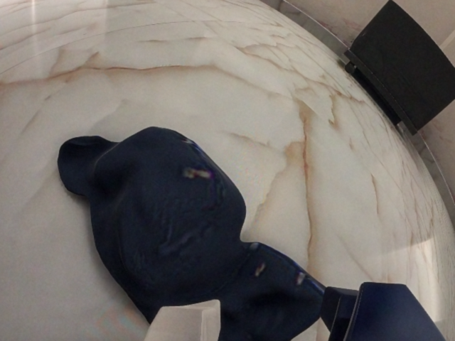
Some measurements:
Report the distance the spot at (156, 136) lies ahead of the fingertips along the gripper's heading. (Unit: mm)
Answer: approx. 42 mm
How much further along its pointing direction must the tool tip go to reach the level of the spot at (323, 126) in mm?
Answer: approx. 234 mm
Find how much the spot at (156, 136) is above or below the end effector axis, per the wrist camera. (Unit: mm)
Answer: up 69 mm
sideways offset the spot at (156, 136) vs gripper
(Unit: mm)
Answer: left 51 mm
